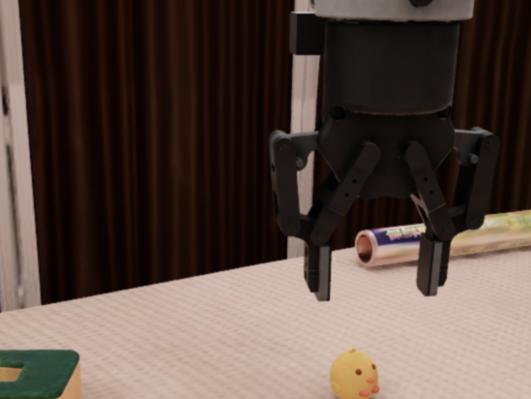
Edge to edge, the small yellow toy bird seen at <354, 377> spans 3.4cm.
The distance between the lens and the long cling wrap roll seen at <520, 223> is 89.2cm.
